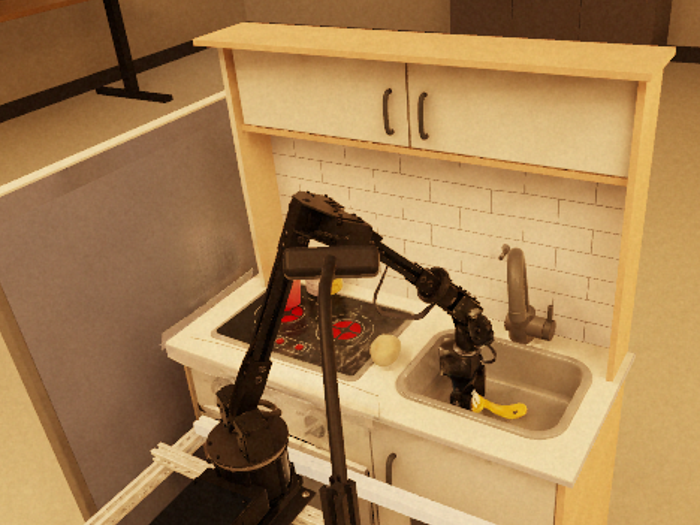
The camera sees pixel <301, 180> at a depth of 1.2 m.
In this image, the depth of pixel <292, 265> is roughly 0.7 m.
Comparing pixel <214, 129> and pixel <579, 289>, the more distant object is pixel <214, 129>.
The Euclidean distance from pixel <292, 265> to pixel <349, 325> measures 0.5 m.
